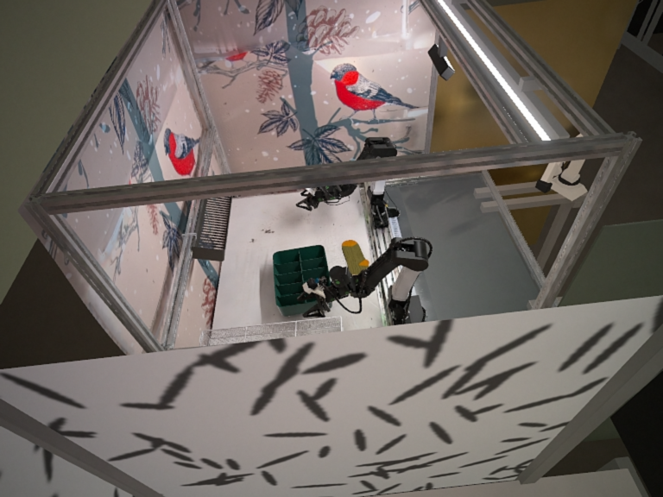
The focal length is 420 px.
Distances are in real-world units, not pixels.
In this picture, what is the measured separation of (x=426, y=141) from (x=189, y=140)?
3.861ft

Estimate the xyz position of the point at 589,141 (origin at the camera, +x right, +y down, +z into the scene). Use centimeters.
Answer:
(46.7, -19.5, 75.3)

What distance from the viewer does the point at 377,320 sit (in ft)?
5.539

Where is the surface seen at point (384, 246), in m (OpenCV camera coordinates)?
(0.250, -0.010, 1.955)

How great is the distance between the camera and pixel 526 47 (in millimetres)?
1016

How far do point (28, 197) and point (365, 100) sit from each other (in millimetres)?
1489

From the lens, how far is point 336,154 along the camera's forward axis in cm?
217.3

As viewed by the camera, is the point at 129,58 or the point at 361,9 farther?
the point at 361,9

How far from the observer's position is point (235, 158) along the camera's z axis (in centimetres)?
216.6

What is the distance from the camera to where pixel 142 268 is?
48.51 inches

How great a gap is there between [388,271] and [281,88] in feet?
3.293

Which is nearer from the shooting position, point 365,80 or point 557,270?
point 557,270

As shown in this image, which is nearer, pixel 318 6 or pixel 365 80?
pixel 318 6

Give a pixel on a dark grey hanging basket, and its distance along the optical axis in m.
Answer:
[198,254], 1.492 m

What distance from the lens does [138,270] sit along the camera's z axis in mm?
1209

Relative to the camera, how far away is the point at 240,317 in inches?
69.09

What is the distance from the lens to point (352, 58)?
179.2 centimetres

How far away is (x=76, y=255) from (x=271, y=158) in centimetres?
141.0
